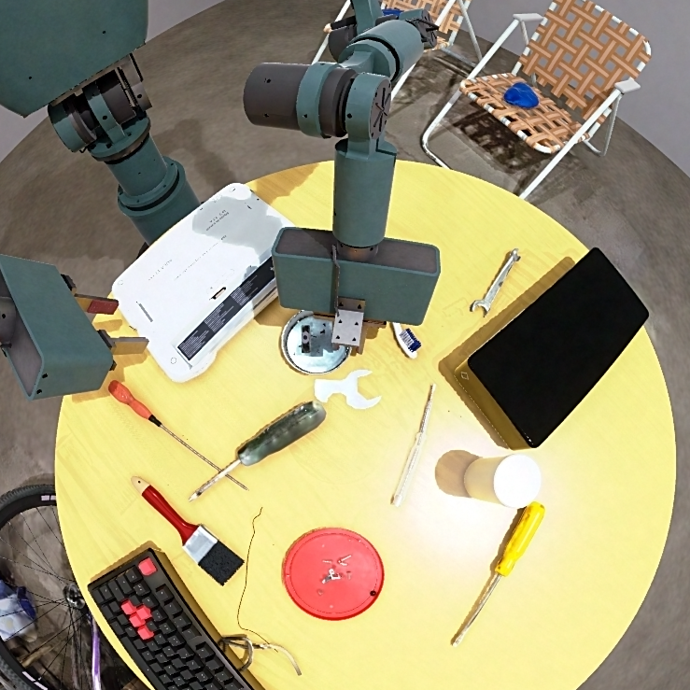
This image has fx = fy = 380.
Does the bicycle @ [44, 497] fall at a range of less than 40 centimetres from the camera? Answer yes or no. No.
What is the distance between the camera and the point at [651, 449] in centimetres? 44.0 centimetres.
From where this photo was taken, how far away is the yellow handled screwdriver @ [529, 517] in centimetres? 39.6 centimetres.
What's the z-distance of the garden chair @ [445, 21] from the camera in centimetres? 135.5 centimetres.
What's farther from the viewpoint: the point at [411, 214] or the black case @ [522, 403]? The point at [411, 214].
